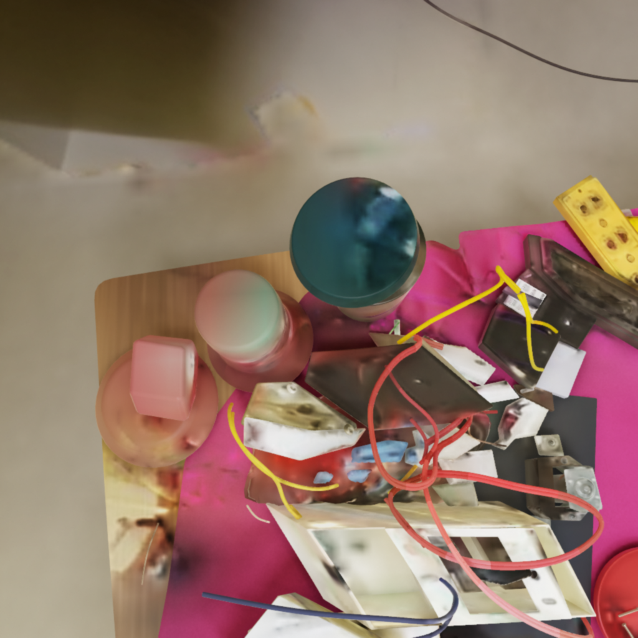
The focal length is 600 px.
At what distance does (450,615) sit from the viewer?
0.436m

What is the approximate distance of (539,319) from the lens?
1.986 feet

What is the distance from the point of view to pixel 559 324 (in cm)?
60.3

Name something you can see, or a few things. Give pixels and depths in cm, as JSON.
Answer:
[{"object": "yellow power strip", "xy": [588, 221], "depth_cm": 61.0}, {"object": "dark grey plastic casing", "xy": [548, 260], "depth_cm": 60.8}, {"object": "translucent pink jar", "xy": [276, 340], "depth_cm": 53.6}]

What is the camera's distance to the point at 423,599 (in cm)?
53.3

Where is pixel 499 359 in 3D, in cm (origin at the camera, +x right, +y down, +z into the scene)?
(17.7, 3.9, 58.9)

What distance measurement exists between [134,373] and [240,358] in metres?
0.101

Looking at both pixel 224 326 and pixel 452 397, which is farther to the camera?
pixel 452 397

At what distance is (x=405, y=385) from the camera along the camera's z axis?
0.552 metres

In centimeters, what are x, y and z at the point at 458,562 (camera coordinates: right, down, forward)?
(11.2, 19.6, 48.6)

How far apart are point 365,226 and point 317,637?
1.110 feet

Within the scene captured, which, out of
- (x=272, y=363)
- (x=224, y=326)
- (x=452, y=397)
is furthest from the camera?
(x=272, y=363)

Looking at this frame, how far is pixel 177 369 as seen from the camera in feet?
1.793

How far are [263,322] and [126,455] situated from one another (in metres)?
0.220

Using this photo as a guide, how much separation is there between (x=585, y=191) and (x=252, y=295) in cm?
36.3

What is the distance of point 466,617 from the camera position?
485mm

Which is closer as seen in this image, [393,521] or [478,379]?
[393,521]

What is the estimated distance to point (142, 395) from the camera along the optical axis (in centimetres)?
54.3
